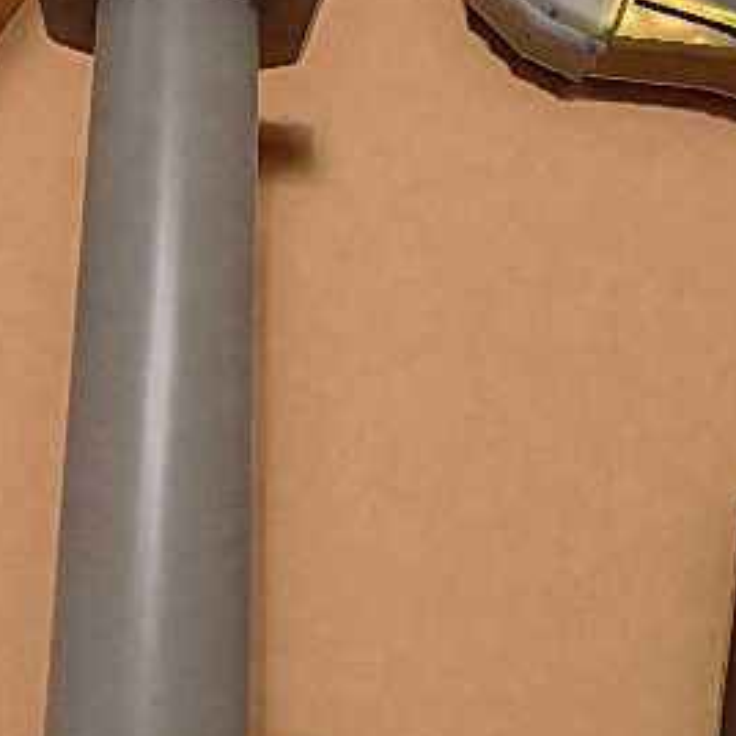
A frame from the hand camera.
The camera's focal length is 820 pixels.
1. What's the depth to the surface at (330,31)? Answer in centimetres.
Looks like 12.0cm.
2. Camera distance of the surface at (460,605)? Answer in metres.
I'd estimate 0.112m.
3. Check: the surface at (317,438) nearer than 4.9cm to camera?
no
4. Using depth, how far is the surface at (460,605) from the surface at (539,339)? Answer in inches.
It's about 1.4in.
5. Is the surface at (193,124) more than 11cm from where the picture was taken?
no
